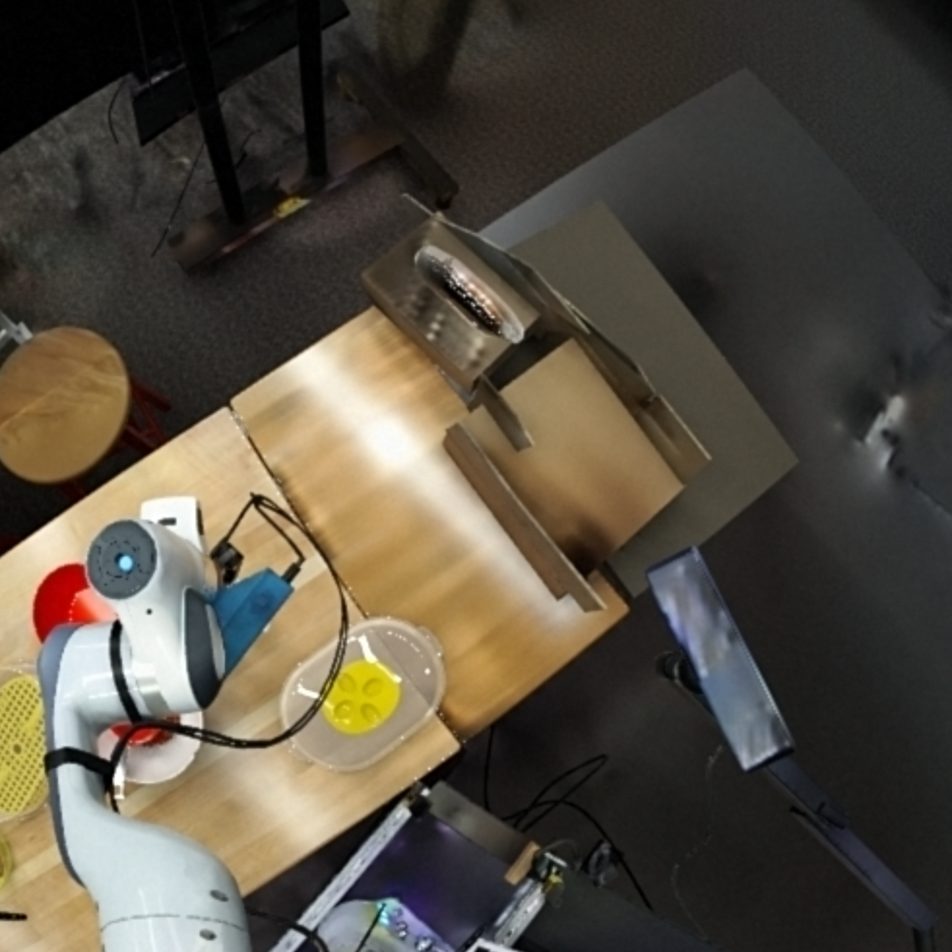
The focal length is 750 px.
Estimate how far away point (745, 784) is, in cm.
193.2
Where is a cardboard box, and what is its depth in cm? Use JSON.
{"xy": [555, 468], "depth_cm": 103.2}
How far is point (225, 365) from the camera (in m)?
1.932
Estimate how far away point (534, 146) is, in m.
2.385
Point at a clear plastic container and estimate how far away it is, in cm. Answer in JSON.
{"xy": [452, 293], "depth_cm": 98.7}
